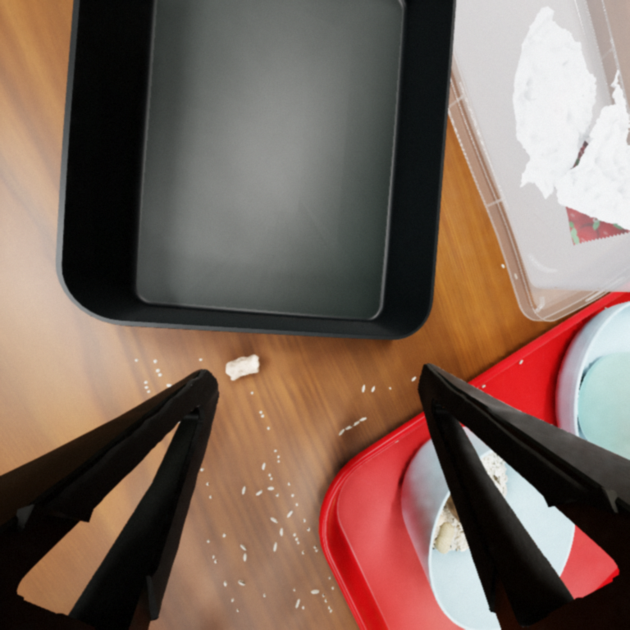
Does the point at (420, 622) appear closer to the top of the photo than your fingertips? no
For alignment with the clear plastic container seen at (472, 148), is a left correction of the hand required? no
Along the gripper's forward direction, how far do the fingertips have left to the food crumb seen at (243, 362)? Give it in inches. ~1.8 inches
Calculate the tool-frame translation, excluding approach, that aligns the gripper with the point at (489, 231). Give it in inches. 6.0 inches right and 1.2 inches up
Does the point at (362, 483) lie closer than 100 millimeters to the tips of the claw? no
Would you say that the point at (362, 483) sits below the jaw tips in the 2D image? yes
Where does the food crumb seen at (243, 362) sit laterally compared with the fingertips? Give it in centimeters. 4.6 centimeters left
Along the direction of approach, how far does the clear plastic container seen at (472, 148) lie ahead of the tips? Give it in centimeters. ~15.8 centimeters
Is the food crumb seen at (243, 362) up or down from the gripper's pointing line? down
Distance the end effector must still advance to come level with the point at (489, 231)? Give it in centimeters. ~14.6 centimeters
